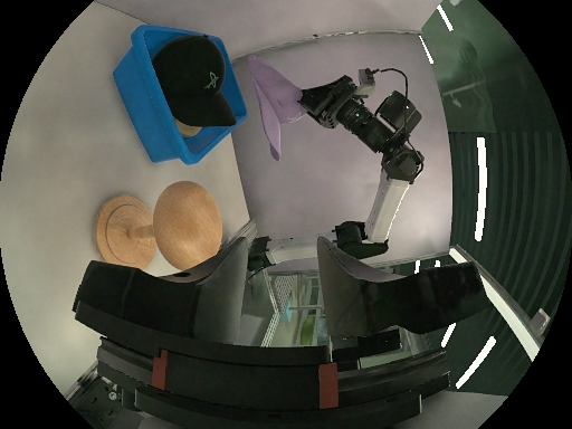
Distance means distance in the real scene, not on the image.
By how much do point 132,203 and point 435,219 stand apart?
3.435ft

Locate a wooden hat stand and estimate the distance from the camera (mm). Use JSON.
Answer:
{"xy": [179, 234], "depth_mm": 193}

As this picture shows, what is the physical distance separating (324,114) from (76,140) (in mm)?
447

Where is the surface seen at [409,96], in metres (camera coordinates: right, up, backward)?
(0.504, 0.482, -0.599)

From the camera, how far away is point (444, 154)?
0.630 m

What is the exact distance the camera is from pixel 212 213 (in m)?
0.248

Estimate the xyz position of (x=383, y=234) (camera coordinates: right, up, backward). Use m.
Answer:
(0.239, -0.048, -0.443)

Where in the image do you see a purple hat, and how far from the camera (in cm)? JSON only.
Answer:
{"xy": [284, 111], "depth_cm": 34.9}

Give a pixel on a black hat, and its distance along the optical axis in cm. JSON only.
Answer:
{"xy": [194, 88], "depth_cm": 31.2}

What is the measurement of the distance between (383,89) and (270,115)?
61.0 cm

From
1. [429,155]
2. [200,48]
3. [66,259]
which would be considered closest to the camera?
[66,259]

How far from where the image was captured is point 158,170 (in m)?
0.381

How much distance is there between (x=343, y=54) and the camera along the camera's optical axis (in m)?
0.605

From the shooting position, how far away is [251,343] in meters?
0.684

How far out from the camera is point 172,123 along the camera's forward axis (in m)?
0.275

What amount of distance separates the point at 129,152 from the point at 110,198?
10.6 cm

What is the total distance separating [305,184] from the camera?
80.3 cm

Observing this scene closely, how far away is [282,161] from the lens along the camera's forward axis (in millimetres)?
795

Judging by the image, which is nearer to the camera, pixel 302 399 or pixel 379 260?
pixel 302 399

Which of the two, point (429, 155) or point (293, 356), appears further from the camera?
point (429, 155)
